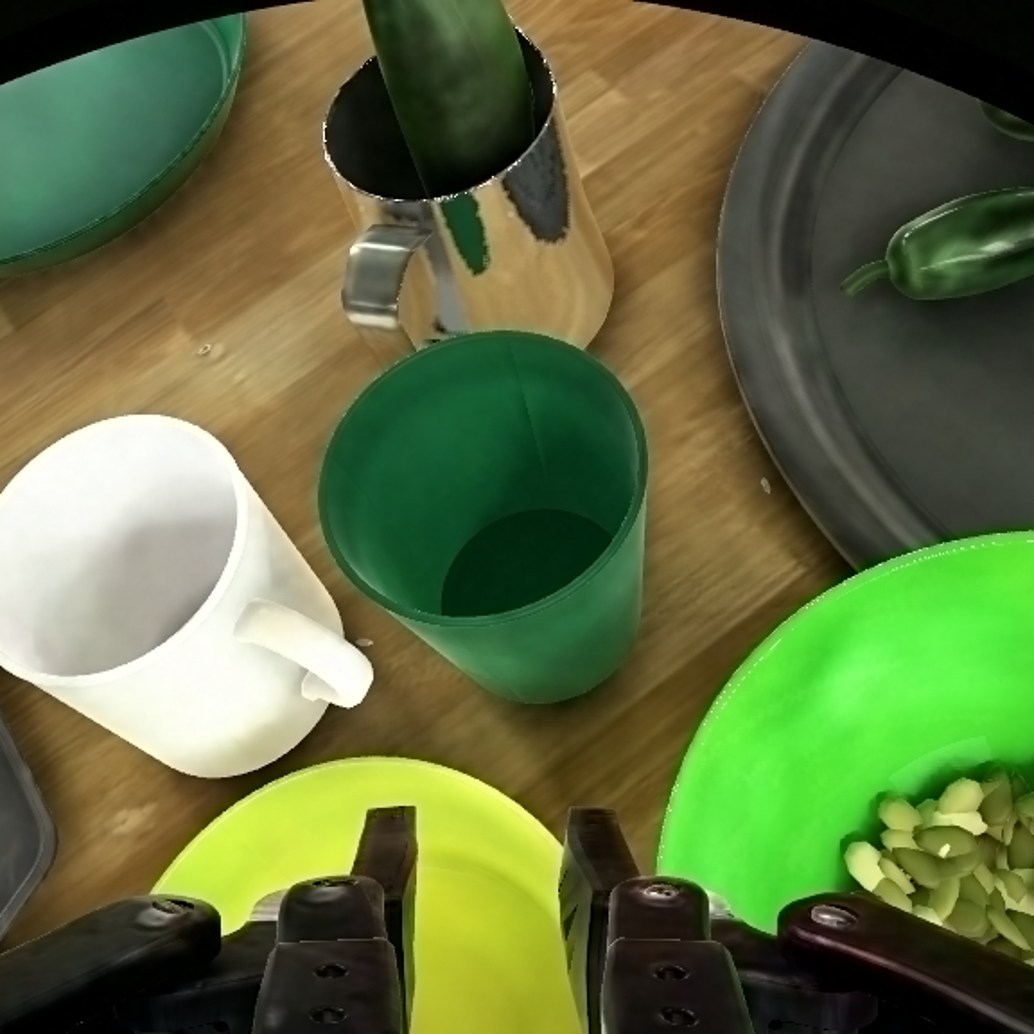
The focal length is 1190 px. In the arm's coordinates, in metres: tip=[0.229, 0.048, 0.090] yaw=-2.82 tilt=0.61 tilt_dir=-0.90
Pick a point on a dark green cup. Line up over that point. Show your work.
Dark green cup: pixel (492, 465)
Where the gripper would land: (593, 970)
Gap right in the image: about -0.021 m
Gap up in the image: about 0.128 m
Image right, in the arm's axes = (cos(yaw), sin(yaw)) = (cos(-2.82), sin(-2.82)) = (-0.949, -0.316)
Image up, in the arm's axes = (-sin(yaw), cos(yaw)) = (0.316, -0.949)
Move = gap right * image right + gap up * image up = -0.021 * (-0.949, -0.316) + 0.128 * (0.316, -0.949) = (0.060, -0.115) m
New position = tip + move = (0.229, 0.048) + (0.060, -0.115) = (0.289, -0.067) m
Distance to move = sqrt(0.060^2 + (-0.115)^2) = 0.130 m
Lined up before moving (within 0.02 m)? 0.130 >= 0.02, so no
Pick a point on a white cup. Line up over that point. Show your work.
White cup: pixel (135, 543)
Where the gripper would land: (593, 970)
Gap right in the image: about -0.123 m
Gap up in the image: about 0.115 m
Image right, in the arm's axes = (cos(yaw), sin(yaw)) = (cos(-2.82), sin(-2.82)) = (-0.949, -0.316)
Image up, in the arm's axes = (-sin(yaw), cos(yaw)) = (0.316, -0.949)
Move = gap right * image right + gap up * image up = -0.123 * (-0.949, -0.316) + 0.115 * (0.316, -0.949) = (0.153, -0.070) m
New position = tip + move = (0.229, 0.048) + (0.153, -0.070) = (0.382, -0.022) m
Distance to move = sqrt(0.153^2 + (-0.070)^2) = 0.168 m
Lined up before moving (within 0.02 m)? 0.168 >= 0.02, so no
